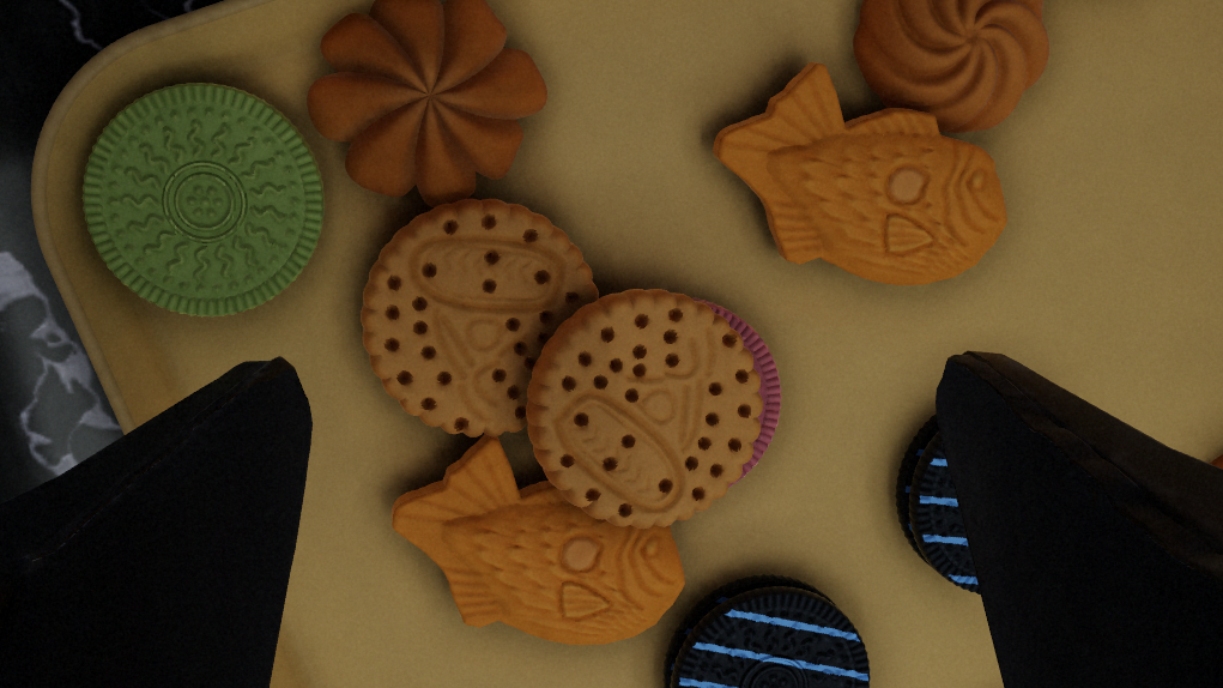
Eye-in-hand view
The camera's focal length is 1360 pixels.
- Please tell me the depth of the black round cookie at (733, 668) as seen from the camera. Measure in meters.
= 0.305
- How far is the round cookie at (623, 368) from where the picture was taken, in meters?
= 0.274
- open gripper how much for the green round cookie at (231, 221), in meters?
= 0.045
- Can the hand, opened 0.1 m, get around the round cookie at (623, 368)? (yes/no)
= yes
